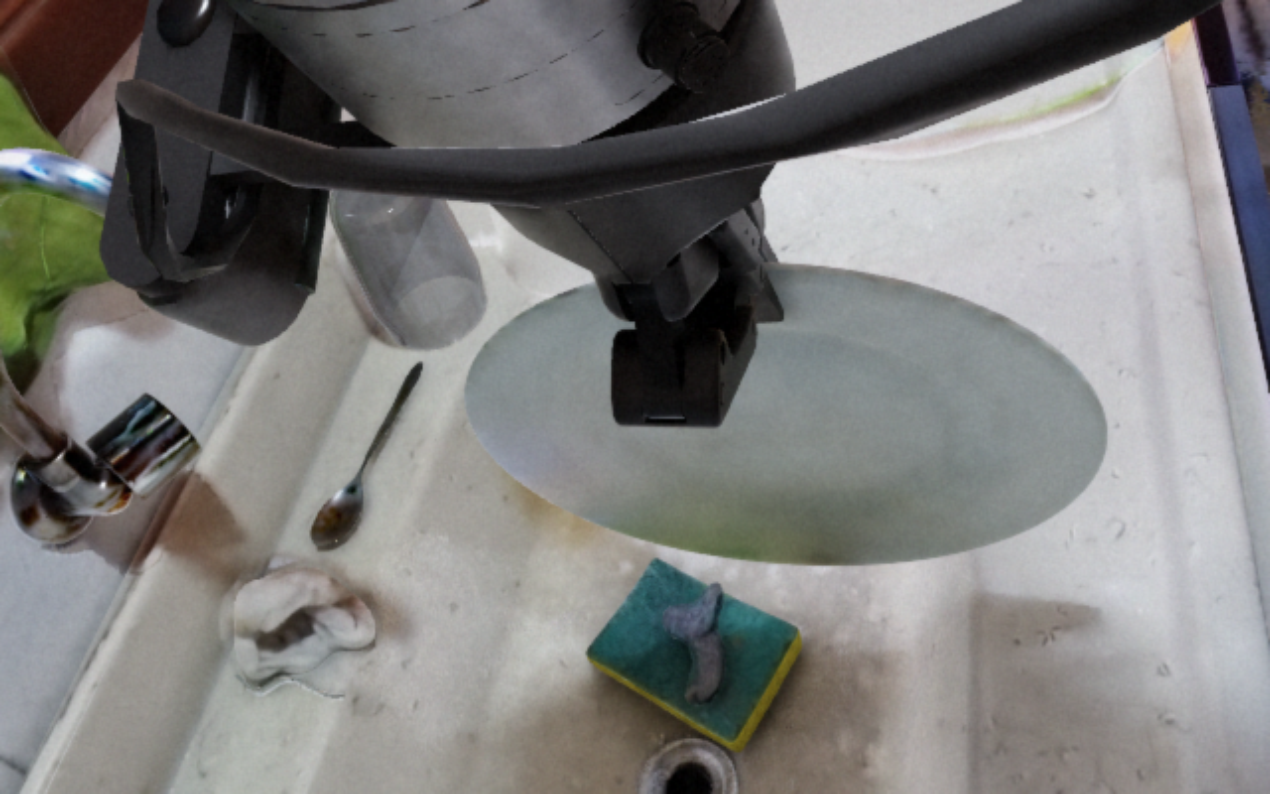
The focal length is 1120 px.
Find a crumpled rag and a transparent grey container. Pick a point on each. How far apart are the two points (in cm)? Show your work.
Crumpled rag: at (278, 622), depth ≈ 62.8 cm
Transparent grey container: at (439, 308), depth ≈ 74.8 cm
Difference in the image plane ≈ 19.8 cm
Depth difference = 74.8 − 62.8 = 12.0 cm
Total distance = √(difference in the image plane² + depth difference²) = √(19.8² + 12.0²) = 23.2 cm
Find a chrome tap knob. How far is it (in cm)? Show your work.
Location: (143, 439)
Edges: (115, 416), (170, 479)
Size in pixels = √((170 − 115)² + (479 − 416)²) = 84 px
Actual size ≈ 4.2 cm
Distance from the camera = focal length × actual size / size in pixels = 1120 × 4.2 / 84 = 56.0 cm
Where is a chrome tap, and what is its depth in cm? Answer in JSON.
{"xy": [70, 491], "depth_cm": 54.9}
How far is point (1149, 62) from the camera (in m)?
0.72
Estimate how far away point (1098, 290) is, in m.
0.64
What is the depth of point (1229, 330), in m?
0.61
